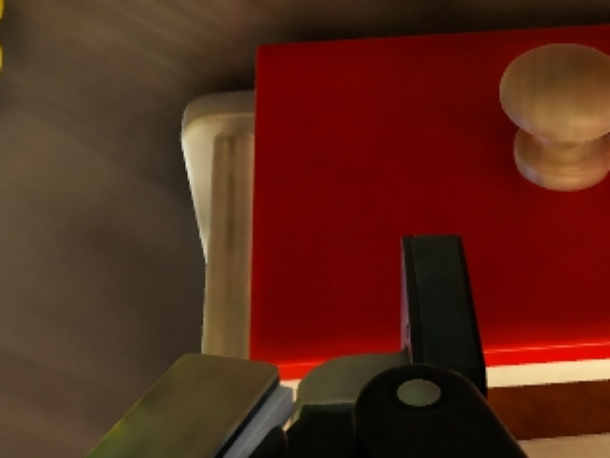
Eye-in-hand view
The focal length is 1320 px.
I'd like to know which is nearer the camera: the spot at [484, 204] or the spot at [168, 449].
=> The spot at [168, 449].
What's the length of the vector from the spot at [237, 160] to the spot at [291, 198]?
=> 47 mm.
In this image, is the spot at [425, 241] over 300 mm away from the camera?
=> Nope.
